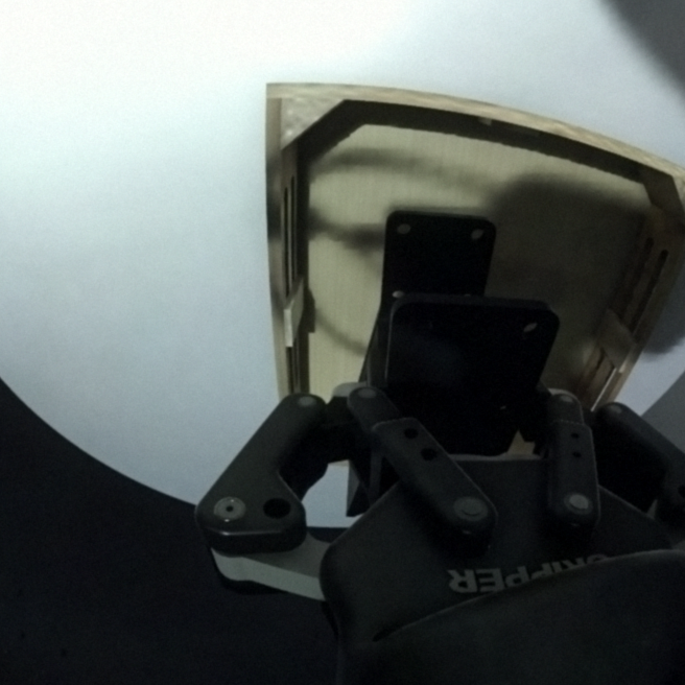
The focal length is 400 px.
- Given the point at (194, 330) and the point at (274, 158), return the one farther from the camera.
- The point at (194, 330)
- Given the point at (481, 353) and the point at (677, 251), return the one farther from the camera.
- The point at (677, 251)
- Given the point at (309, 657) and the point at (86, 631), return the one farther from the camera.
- The point at (309, 657)
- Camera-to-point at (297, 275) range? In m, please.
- 0.292 metres
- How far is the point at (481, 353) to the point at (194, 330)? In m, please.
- 0.273 metres
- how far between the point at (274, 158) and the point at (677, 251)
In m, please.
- 0.267 metres
